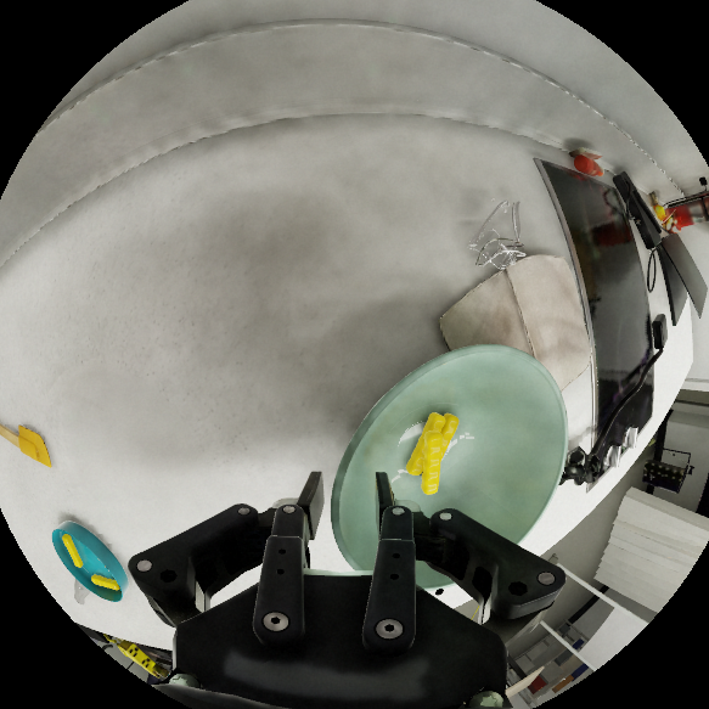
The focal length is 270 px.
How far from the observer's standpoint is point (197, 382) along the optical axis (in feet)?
0.59

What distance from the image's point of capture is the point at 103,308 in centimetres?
16.2

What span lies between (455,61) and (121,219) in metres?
0.34

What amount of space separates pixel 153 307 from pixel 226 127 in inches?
7.04

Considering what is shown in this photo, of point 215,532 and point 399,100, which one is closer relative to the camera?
point 215,532

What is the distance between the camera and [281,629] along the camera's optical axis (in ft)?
0.12

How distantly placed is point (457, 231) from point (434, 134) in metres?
0.12

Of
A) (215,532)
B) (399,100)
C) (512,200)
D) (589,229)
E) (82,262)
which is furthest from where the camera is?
(589,229)

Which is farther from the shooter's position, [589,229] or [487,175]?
[589,229]

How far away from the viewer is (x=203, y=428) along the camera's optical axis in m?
0.18

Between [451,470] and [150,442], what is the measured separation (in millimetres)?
258

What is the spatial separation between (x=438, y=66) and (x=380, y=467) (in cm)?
36.3

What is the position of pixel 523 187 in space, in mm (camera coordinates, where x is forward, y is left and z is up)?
(232, -197, 196)

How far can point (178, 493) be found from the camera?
0.585 feet

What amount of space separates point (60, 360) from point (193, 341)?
0.17 m

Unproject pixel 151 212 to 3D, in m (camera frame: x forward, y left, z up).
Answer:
(0.167, 0.178, 0.123)

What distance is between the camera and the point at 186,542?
0.06 m

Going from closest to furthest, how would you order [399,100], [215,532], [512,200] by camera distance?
1. [215,532]
2. [399,100]
3. [512,200]

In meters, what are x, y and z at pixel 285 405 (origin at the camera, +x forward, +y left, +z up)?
(0.194, 0.051, -0.038)

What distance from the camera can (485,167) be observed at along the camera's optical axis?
0.728ft

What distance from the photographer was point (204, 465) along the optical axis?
183mm

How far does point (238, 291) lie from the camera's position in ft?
0.61

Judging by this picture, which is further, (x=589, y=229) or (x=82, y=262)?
(x=589, y=229)
